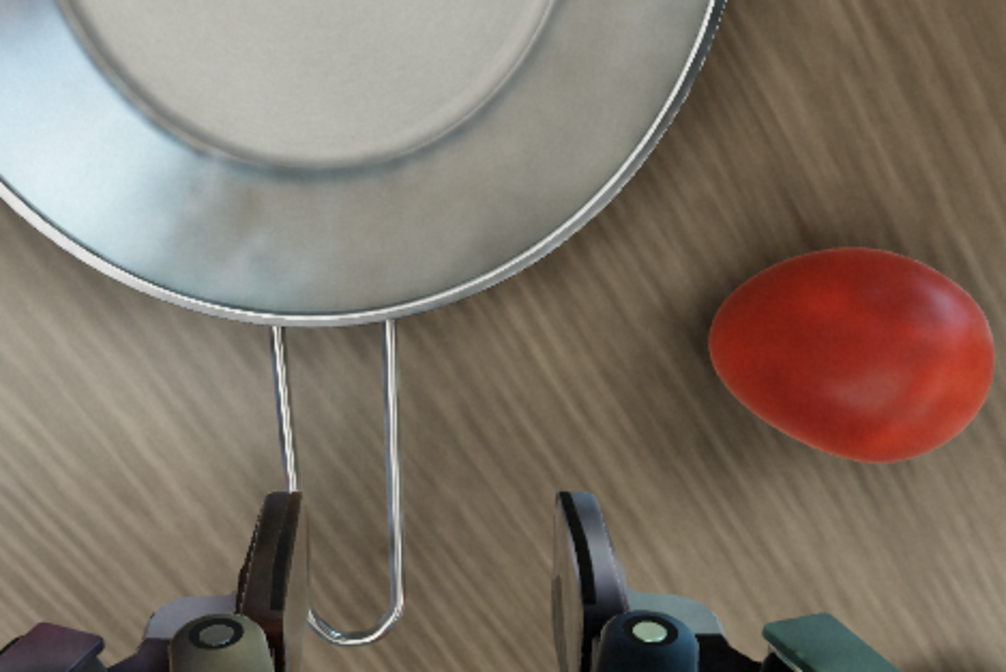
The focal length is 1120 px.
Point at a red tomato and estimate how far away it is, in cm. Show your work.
Location: (912, 336)
Edges: (736, 289), (977, 410)
Apparent size = √((977 - 736)² + (410 - 289)²) = 270 px
True size ≈ 4.7 cm
Depth = focal length · true size / apparent size = 1120 · 4.7 / 270 = 19.5 cm
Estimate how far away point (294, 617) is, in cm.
16.3
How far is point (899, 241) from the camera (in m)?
0.218
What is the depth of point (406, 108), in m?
0.205
